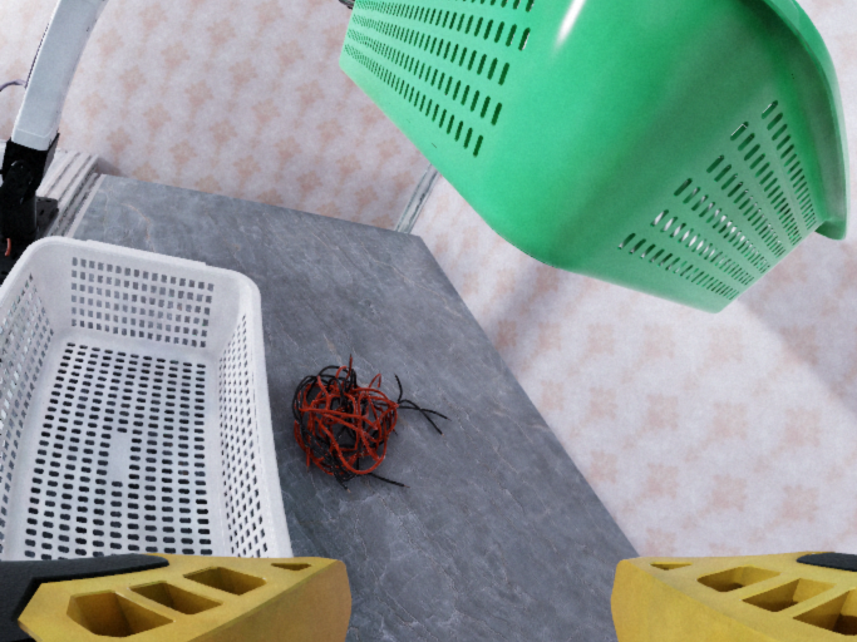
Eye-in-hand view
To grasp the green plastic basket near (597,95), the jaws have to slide right.
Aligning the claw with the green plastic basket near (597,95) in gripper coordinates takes 3 cm to the right and 11 cm up.
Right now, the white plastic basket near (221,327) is 43 cm from the gripper tips.
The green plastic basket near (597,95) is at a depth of 9 cm.
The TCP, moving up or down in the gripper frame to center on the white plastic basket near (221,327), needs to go 3 cm up.
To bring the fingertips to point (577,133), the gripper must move 2 cm to the right, 10 cm up and 3 cm forward.
